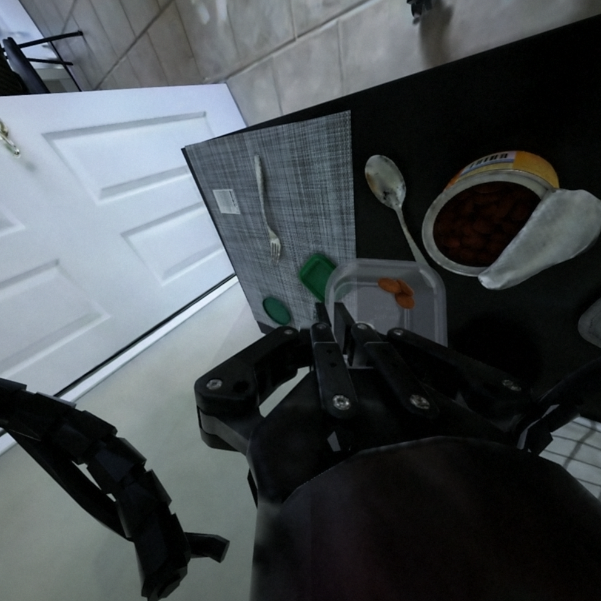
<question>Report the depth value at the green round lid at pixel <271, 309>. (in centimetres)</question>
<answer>around 58.9 cm</answer>
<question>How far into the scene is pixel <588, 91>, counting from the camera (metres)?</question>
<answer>around 0.154 m</answer>
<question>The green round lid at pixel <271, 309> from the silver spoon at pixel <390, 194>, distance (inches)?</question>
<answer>around 15.7 in</answer>
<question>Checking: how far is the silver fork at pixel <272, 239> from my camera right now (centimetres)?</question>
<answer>around 42.4 cm</answer>
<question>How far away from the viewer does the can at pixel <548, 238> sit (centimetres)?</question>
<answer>around 15.5 cm</answer>
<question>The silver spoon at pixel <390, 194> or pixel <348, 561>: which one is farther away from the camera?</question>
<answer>the silver spoon at pixel <390, 194></answer>
